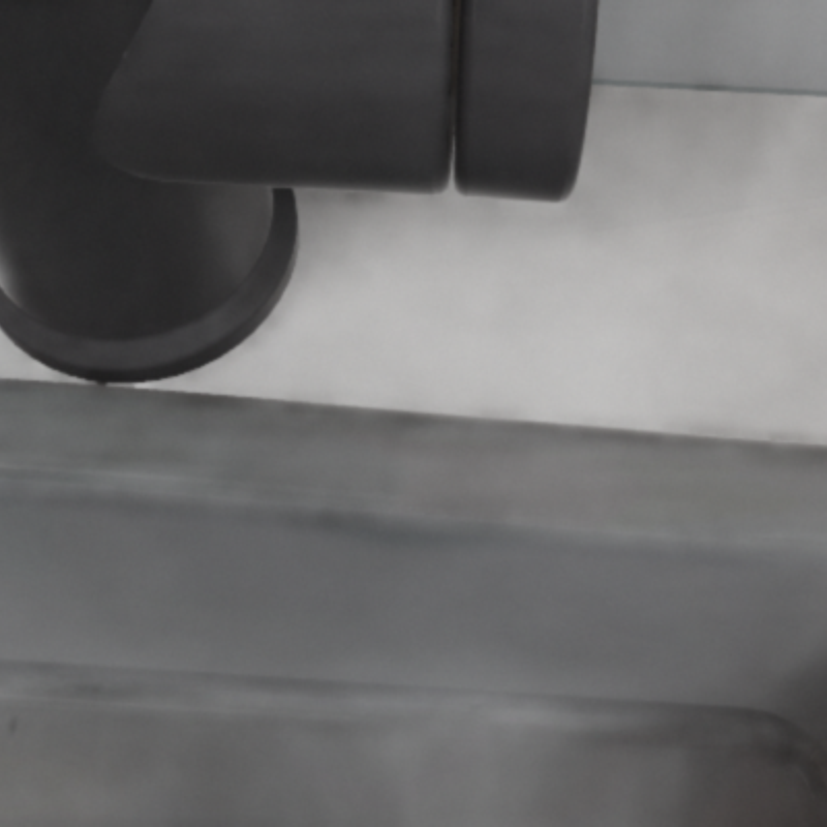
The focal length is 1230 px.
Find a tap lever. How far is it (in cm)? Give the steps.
Position in the image: (503, 158)
Opposite edges: (456, 95), (589, 102)
Apparent size = √((589 − 456)² + (102 − 95)²) = 133 px
Actual size ≈ 1.0 cm
Distance = focal length × actual size / apparent size = 1230 × 1.0 / 133 = 9.2 cm
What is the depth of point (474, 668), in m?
0.169
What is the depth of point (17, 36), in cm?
8.9
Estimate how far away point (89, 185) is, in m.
0.106
